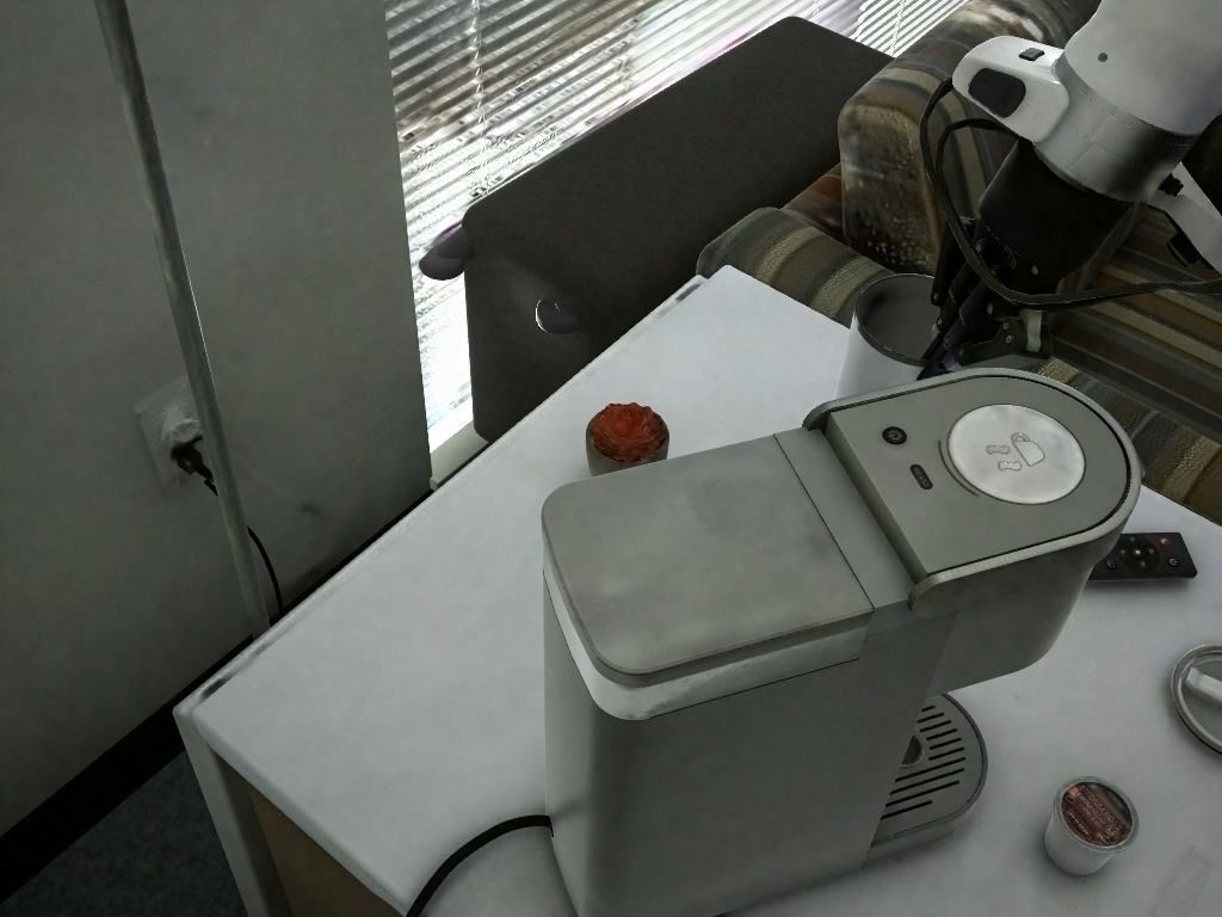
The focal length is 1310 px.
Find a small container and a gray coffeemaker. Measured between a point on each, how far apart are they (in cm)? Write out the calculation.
Small container: pixel (1090, 823), depth ≈ 77.2 cm
Gray coffeemaker: pixel (690, 780), depth ≈ 62.9 cm
Offset in the image plane ≈ 25.1 cm
Depth offset = 77.2 - 62.9 = 14.3 cm
Total distance = √(offset in the image plane² + depth offset²) = √(25.1² + 14.3²) = 28.9 cm
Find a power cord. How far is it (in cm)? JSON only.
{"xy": [436, 882], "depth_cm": 76.5}
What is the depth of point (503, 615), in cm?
91.1
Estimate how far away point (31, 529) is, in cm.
121.4
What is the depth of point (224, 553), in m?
1.462
